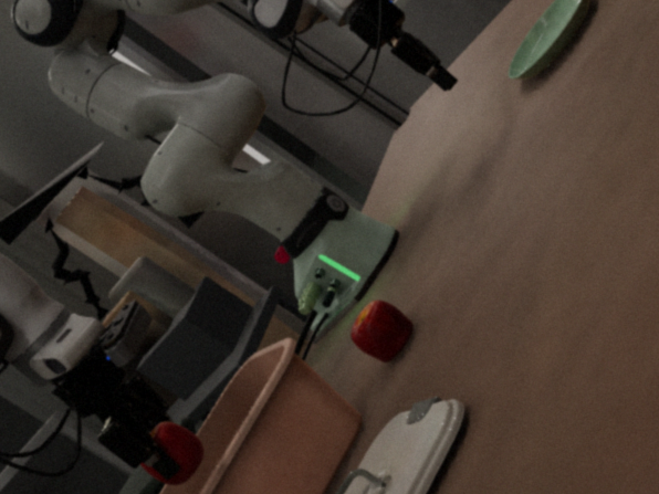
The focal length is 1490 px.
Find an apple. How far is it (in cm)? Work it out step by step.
Position in the image: (385, 325)
Edges: (366, 353), (396, 308)
Span in pixels = sqrt((396 - 366)^2 + (353 - 308)^2) = 54 px
Real span: about 7.3 cm
Distance from the camera = focal length * real span / span in pixels = 1490 * 7.3 / 54 = 201.4 cm
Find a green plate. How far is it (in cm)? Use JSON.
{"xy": [523, 63], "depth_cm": 244.7}
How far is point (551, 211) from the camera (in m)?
1.88
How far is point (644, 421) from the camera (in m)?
1.29
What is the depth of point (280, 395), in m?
1.90
